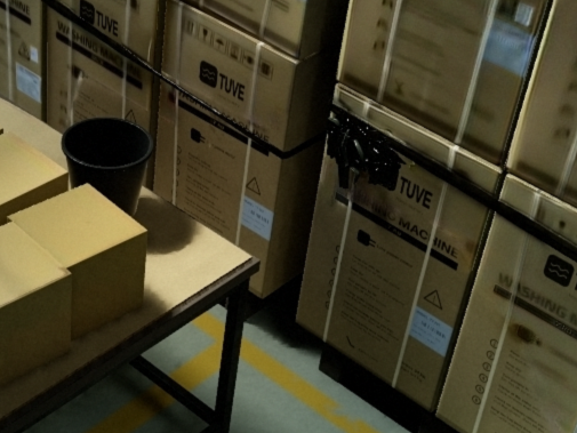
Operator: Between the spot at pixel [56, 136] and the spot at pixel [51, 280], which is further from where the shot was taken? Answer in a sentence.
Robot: The spot at pixel [56, 136] lies farther out.
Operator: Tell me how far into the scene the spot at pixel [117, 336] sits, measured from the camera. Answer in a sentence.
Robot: The spot at pixel [117, 336] sits about 2.97 m away.
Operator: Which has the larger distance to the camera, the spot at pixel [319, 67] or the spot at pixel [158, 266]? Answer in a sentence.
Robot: My answer is the spot at pixel [319, 67].
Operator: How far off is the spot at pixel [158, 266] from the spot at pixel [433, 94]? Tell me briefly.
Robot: Estimated: 0.92 m.
